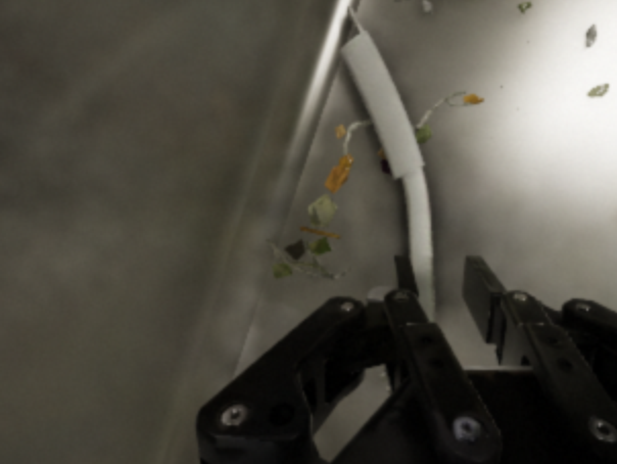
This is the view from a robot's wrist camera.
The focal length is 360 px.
[INFO] point (x=201, y=340) camera depth: 0.23 m
[INFO] point (x=209, y=54) compared to point (x=540, y=182), nearer: point (x=209, y=54)
[INFO] point (x=129, y=1) → point (x=540, y=182) length: 0.19 m
[INFO] point (x=129, y=1) depth estimate: 0.10 m
[INFO] point (x=419, y=344) z-depth: 0.09 m
[INFO] viewer distance to point (x=74, y=146): 0.11 m
[INFO] real distance point (x=209, y=54) to point (x=201, y=340): 0.16 m
[INFO] point (x=154, y=119) camera distance: 0.13 m
